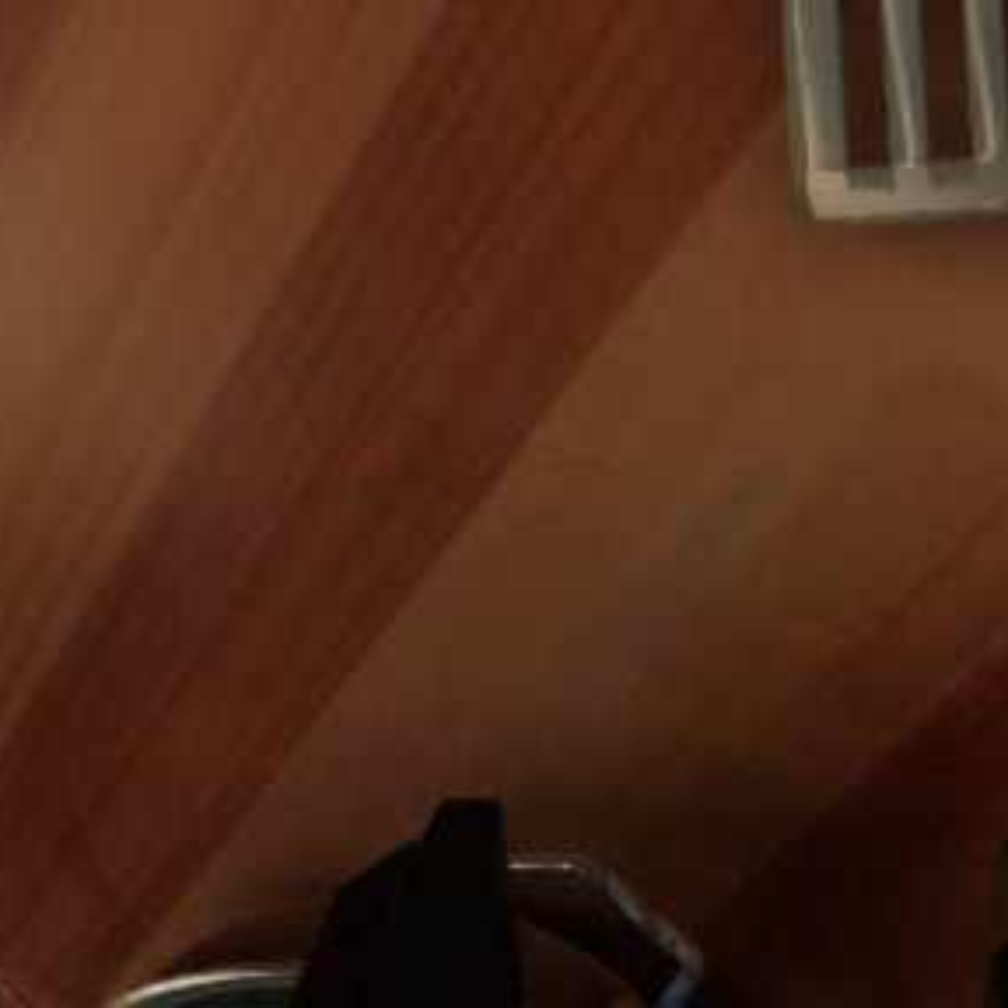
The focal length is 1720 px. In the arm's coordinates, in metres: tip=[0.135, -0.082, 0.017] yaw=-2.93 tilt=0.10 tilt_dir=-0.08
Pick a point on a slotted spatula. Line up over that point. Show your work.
Slotted spatula: pixel (978, 190)
Spot straight below the gripper: (805, 442)
Offset right in the image ≈ 0.014 m
Offset up in the image ≈ 0.039 m
Image right, in the arm's axes = (cos(yaw), sin(yaw)) = (cos(-2.93), sin(-2.93)) = (-0.978, -0.210)
Image up, in the arm's axes = (-sin(yaw), cos(yaw)) = (0.210, -0.978)
Move = offset right * image right + offset up * image up = 0.014 * (-0.978, -0.210) + 0.039 * (0.210, -0.978) = (-0.006, -0.041) m
Goal = tip + move = (0.135, -0.082) + (-0.006, -0.041) = (0.129, -0.123) m
Distance to move = sqrt((-0.006)^2 + (-0.041)^2) = 0.041 m
Lined up before moving (within 0.02 m)? 0.041 >= 0.02, so no
